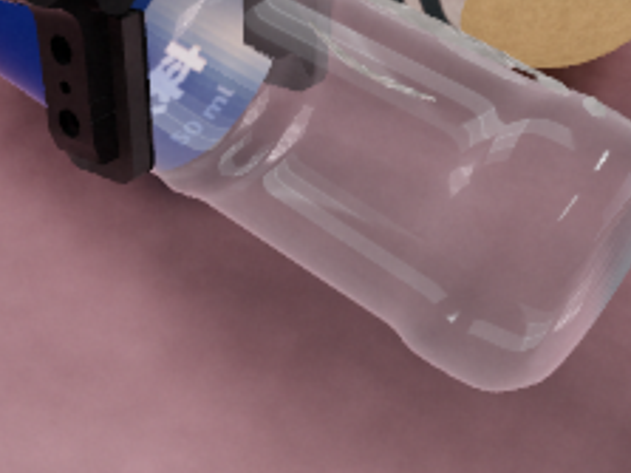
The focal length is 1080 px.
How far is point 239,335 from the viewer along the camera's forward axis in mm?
230

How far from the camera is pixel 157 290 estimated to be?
23.5 centimetres

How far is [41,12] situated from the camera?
210 mm

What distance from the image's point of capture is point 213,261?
0.247 metres

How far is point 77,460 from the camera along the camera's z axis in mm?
196

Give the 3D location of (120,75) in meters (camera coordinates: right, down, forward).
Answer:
(-0.040, -0.033, 0.215)

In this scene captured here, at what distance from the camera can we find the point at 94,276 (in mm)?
234

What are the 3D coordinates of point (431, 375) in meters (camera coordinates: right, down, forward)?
(0.024, 0.029, 0.235)

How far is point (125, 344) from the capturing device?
0.220m

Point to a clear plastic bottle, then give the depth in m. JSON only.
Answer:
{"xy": [533, 185], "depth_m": 0.190}

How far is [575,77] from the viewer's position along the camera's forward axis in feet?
1.164
